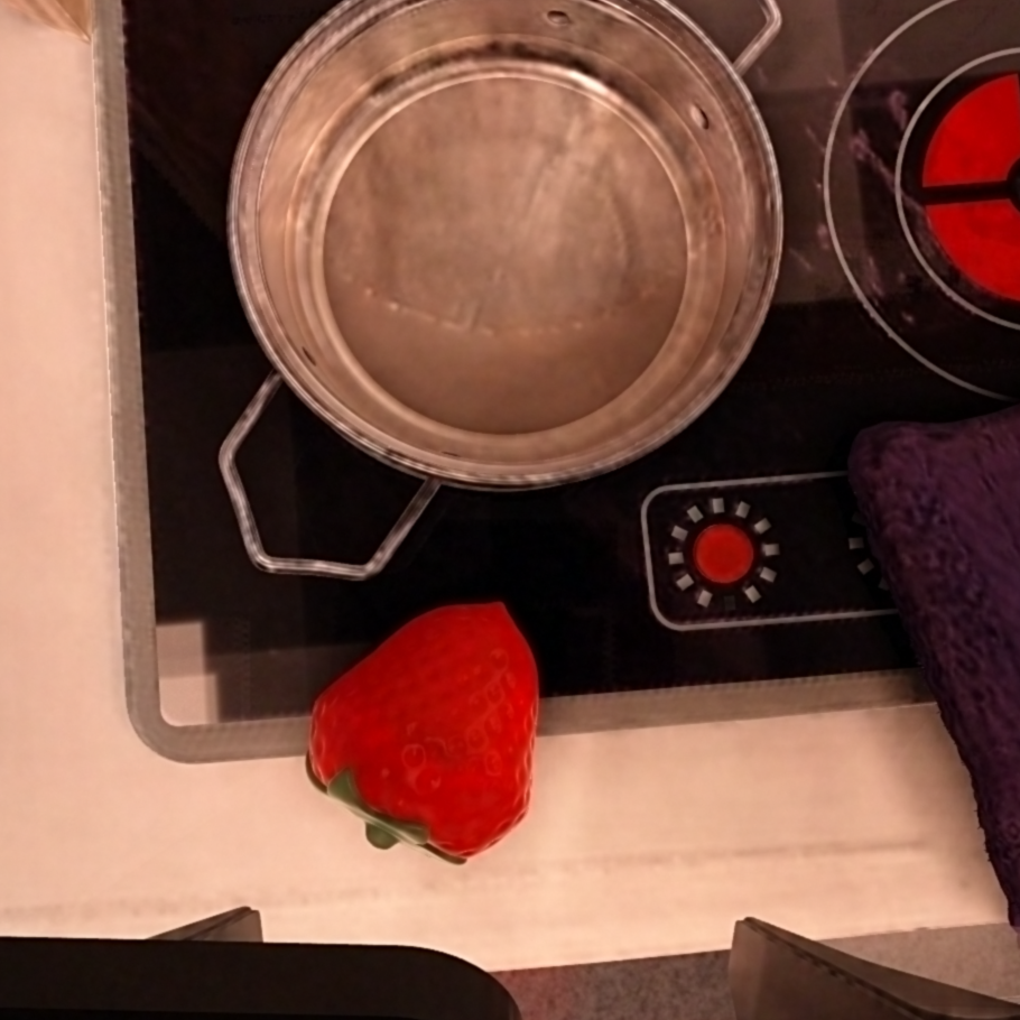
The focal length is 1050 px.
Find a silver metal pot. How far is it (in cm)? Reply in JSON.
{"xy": [493, 323], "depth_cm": 21.7}
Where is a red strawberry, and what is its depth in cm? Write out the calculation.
Position in the image: (406, 772)
Opposite edges: (350, 816), (535, 664)
Span in the image = sqrt((535 - 350)^2 + (816 - 664)^2) = 239 px
True span ≈ 4.1 cm
Depth = focal length * true span / span in the image = 1050 * 4.1 / 239 = 18.0 cm
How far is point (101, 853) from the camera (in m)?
0.21
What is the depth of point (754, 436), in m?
0.22
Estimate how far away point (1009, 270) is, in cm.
22.0
